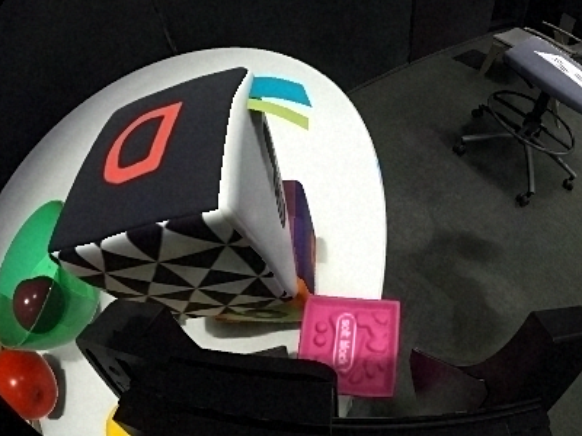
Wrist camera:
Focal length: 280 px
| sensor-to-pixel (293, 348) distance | 19.6 cm. |
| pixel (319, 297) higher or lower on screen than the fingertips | Higher. |
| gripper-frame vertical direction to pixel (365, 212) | Up. |
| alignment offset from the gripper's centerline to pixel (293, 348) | Left by 4.0 cm, down by 2.8 cm. |
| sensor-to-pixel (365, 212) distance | 24.7 cm. |
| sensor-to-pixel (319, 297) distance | 15.7 cm. |
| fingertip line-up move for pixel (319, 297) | Left by 1.8 cm, up by 3.1 cm. |
